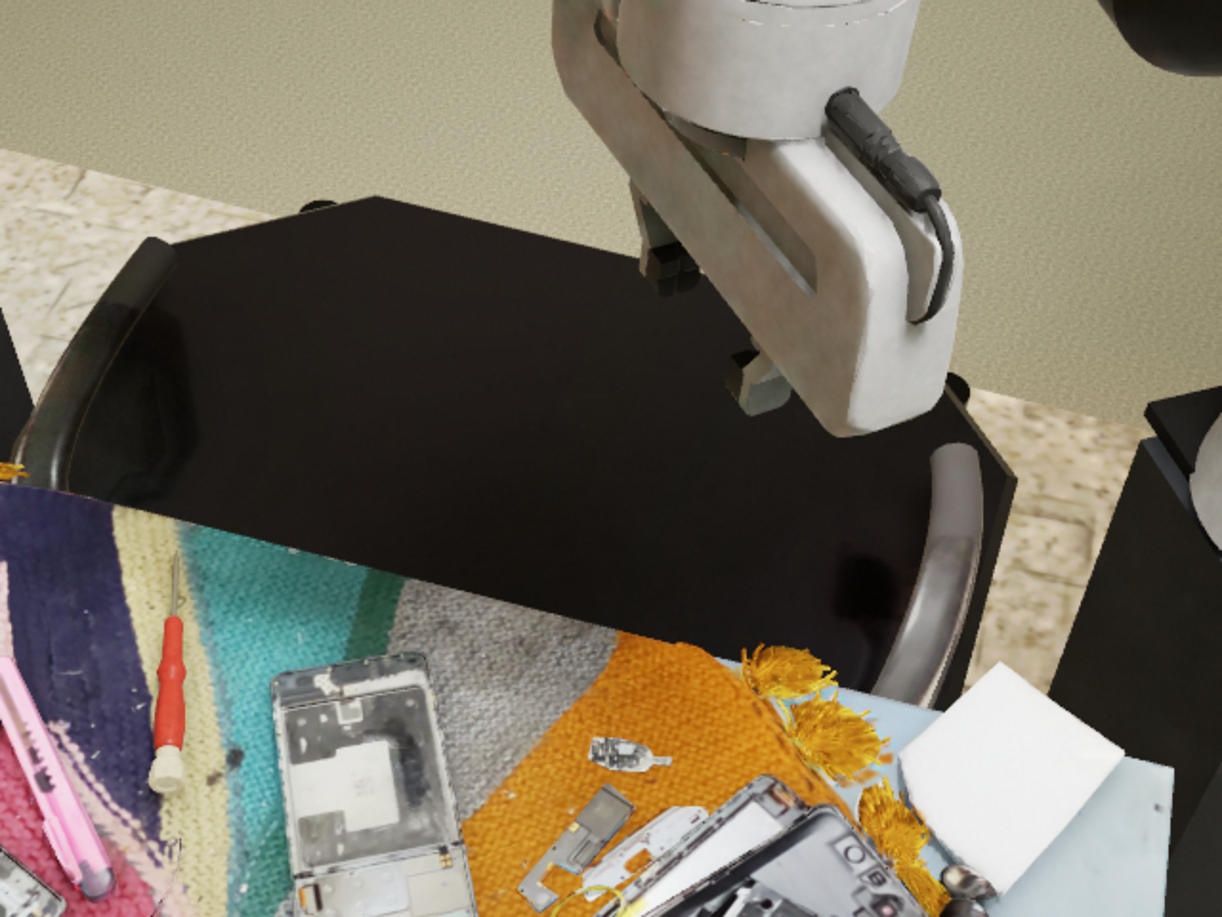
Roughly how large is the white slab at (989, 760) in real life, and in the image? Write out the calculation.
True size ≈ 7.3 cm
Edge pixels: (941, 716), (1063, 827)
Size in pixels = sqrt((1063 - 941)^2 + (827 - 716)^2) = 165 px
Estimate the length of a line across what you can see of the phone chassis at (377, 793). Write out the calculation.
True size ≈ 7.5 cm
Edge pixels: (282, 808), (452, 782)
Size in pixels = sqrt((452 - 282)^2 + (808 - 782)^2) = 172 px
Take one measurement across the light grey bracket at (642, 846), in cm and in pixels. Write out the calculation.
True size ≈ 5.6 cm
Edge pixels: (597, 884), (692, 806)
Size in pixels = sqrt((692 - 597)^2 + (884 - 806)^2) = 123 px
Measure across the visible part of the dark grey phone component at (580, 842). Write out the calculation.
True size ≈ 6.5 cm
Edge pixels: (528, 904), (622, 794)
Size in pixels = sqrt((622 - 528)^2 + (904 - 794)^2) = 145 px
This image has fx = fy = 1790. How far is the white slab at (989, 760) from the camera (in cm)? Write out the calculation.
Distance from the camera = focal length * true size / size in pixels = 1790 * 7.3 / 165 = 79.2 cm
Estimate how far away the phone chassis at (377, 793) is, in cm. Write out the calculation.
Distance from the camera = focal length * true size / size in pixels = 1790 * 7.5 / 172 = 78.1 cm
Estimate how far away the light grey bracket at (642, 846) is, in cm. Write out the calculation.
Distance from the camera = focal length * true size / size in pixels = 1790 * 5.6 / 123 = 81.5 cm
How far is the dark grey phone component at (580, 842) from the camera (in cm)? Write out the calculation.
Distance from the camera = focal length * true size / size in pixels = 1790 * 6.5 / 145 = 80.2 cm
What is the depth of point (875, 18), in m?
0.495
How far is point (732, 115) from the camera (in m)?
0.512
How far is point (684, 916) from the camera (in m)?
0.747
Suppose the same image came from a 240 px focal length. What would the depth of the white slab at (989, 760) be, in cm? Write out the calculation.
Distance from the camera = focal length * true size / size in pixels = 240 * 7.3 / 165 = 10.6 cm
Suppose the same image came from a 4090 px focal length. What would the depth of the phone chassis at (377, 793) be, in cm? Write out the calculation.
Distance from the camera = focal length * true size / size in pixels = 4090 * 7.5 / 172 = 178.3 cm
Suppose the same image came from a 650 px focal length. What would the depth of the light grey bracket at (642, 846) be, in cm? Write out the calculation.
Distance from the camera = focal length * true size / size in pixels = 650 * 5.6 / 123 = 29.6 cm
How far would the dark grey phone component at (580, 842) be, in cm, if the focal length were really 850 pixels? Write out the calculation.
Distance from the camera = focal length * true size / size in pixels = 850 * 6.5 / 145 = 38.1 cm
